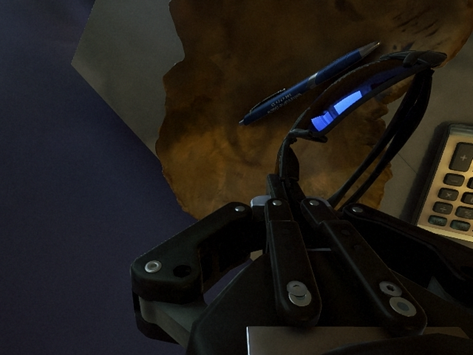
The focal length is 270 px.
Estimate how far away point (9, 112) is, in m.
0.303
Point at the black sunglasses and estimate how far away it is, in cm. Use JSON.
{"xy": [344, 92], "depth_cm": 13.0}
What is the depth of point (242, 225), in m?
0.115
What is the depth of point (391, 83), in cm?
11.6
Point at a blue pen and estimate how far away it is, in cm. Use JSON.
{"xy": [273, 105], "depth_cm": 25.8}
